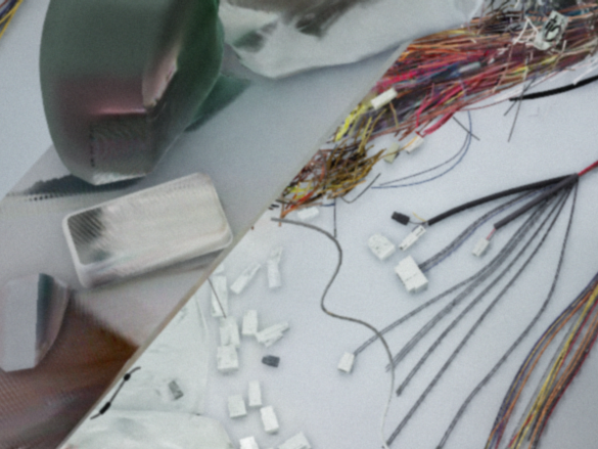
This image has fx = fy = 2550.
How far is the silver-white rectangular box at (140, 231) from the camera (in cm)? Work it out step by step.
Actual span ≈ 13.3 cm
Edge pixels: (71, 254), (221, 206)
Span in the image = √((221 - 71)² + (254 - 206)²) = 157 px
Depth = focal length × actual span / span in the image = 2550 × 13.3 / 157 = 216.0 cm
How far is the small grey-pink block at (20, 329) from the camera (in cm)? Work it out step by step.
Actual span ≈ 8.6 cm
Edge pixels: (8, 371), (38, 273)
Span in the image = √((38 - 8)² + (371 - 273)²) = 102 px
Depth = focal length × actual span / span in the image = 2550 × 8.6 / 102 = 215.0 cm
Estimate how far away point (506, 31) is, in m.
2.586
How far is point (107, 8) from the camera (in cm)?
205.9
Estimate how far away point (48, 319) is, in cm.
214.0
